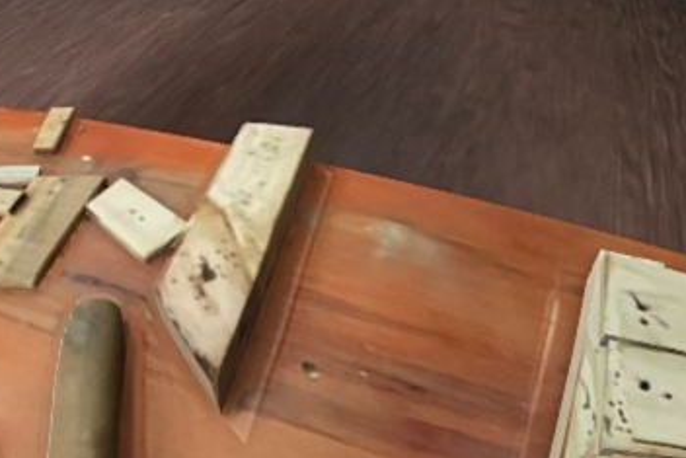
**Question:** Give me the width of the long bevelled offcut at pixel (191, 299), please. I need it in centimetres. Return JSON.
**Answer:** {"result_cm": 5.5}

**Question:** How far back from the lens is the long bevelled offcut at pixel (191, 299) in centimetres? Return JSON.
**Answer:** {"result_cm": 29.6}

